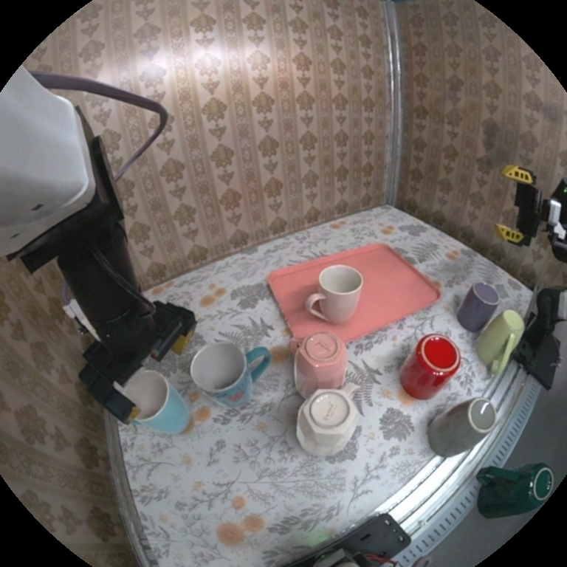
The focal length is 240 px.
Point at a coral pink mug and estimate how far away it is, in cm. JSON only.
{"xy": [317, 368], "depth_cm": 28.9}
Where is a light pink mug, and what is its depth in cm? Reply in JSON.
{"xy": [339, 304], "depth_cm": 40.6}
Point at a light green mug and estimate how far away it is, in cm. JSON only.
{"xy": [507, 325], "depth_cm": 28.5}
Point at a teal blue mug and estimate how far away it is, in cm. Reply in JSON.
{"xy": [221, 379], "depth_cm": 37.0}
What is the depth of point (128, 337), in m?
0.161
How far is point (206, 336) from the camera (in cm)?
47.5
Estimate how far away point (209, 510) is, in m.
0.216
